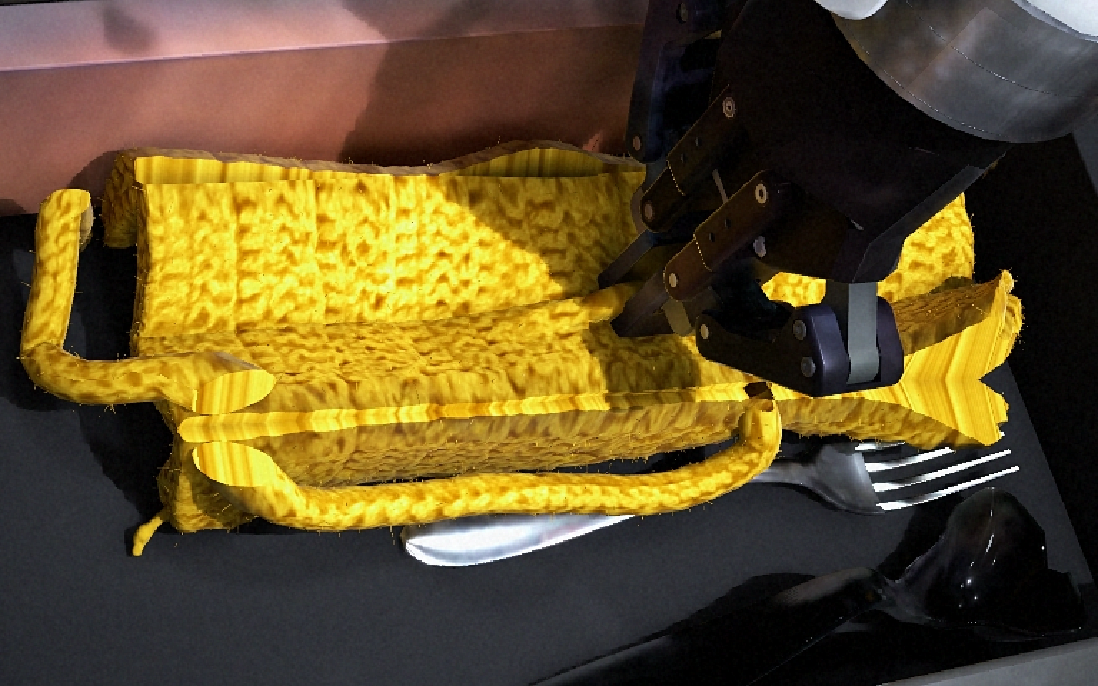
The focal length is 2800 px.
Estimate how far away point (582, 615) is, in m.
0.805
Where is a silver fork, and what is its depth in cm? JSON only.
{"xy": [847, 468], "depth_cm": 86.4}
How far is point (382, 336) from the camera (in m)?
0.779
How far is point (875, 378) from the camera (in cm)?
71.9
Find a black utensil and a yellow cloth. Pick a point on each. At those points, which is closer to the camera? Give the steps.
Black utensil: at (952, 590), depth ≈ 85.9 cm
Yellow cloth: at (236, 319), depth ≈ 76.6 cm
Compare the depths: 76.6 < 85.9
Closer: yellow cloth
